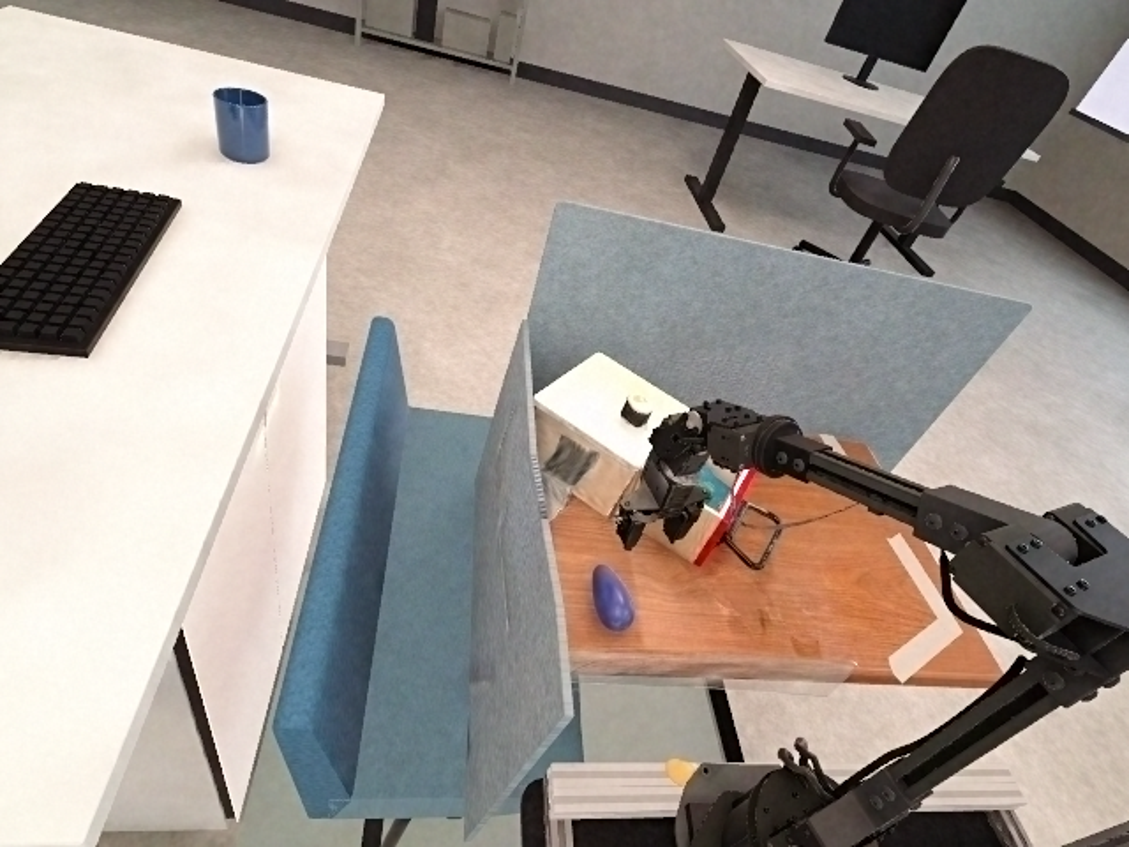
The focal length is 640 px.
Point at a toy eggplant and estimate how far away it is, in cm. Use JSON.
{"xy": [613, 606], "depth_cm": 63.8}
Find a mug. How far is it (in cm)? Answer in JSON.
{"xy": [246, 108], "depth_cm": 100.9}
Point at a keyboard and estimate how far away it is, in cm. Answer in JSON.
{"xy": [83, 230], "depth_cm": 79.8}
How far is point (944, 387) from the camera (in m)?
0.967
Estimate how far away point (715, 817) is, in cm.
53.5
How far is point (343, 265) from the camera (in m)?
2.213
